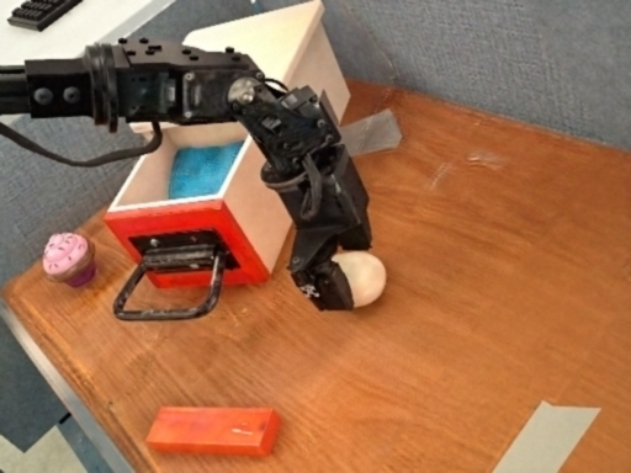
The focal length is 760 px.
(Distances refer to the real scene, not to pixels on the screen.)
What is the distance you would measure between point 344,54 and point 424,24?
0.497ft

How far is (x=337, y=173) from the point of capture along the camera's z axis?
1.499ft

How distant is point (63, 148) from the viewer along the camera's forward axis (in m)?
0.766

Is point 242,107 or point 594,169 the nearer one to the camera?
point 242,107

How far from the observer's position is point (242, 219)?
57.9 centimetres

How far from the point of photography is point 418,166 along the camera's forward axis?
633 mm

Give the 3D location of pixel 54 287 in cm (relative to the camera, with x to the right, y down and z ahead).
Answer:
(-25.0, 4.9, 72.5)

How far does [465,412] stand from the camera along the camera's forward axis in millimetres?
450

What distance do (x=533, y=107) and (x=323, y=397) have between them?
28.9 centimetres

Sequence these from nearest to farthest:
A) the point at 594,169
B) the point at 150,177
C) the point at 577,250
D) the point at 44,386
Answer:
1. the point at 577,250
2. the point at 594,169
3. the point at 150,177
4. the point at 44,386

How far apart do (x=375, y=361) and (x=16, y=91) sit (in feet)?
0.904

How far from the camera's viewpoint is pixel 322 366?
520mm

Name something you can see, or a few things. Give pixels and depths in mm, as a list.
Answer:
- red box (166,426): 517 mm

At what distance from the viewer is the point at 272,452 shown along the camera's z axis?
0.485 metres

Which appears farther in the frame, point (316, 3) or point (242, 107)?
point (316, 3)

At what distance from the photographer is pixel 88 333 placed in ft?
2.141

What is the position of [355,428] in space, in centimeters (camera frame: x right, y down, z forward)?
(2.5, 12.0, 47.3)

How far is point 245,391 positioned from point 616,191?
0.966 ft
